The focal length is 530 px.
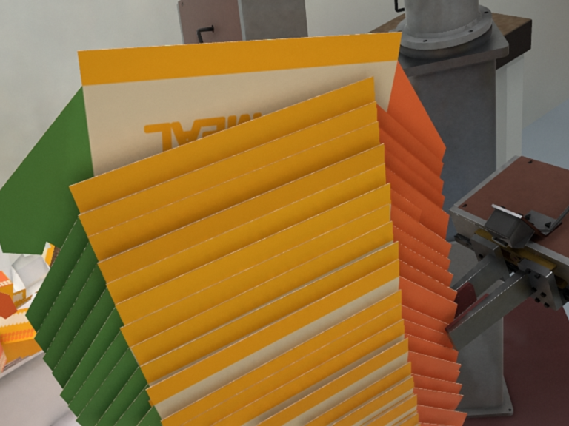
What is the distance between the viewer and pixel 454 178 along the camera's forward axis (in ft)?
2.953

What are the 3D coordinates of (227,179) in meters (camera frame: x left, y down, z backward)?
(0.029, -0.017, -0.273)

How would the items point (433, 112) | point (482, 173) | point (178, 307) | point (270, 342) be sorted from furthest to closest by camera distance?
point (482, 173) → point (433, 112) → point (270, 342) → point (178, 307)

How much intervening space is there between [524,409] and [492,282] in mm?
1041

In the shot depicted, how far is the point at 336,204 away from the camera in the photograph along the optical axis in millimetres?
308

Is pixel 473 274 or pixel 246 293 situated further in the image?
pixel 473 274

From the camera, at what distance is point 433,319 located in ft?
1.264

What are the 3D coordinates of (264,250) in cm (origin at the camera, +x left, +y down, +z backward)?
(1.1, 2.0, -29.2)

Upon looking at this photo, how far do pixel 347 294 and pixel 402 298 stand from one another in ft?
0.174

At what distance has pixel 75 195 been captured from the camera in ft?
0.793

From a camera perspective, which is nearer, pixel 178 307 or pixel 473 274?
pixel 178 307

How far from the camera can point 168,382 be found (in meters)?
0.289

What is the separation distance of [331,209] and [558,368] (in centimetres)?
130.0

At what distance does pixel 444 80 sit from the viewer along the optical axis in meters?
0.790

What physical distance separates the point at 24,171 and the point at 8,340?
2.376 ft

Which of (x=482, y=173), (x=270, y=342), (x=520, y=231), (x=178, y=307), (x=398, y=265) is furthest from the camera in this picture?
(x=482, y=173)

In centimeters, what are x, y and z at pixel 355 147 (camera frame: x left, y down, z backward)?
(-4.0, -3.7, -30.2)

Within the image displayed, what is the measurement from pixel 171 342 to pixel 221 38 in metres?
0.210

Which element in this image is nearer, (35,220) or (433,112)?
(35,220)

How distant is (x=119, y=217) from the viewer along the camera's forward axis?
0.254 m

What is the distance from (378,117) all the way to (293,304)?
11.8 cm

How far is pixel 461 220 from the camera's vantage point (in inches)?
18.40

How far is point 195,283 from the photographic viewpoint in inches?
11.04
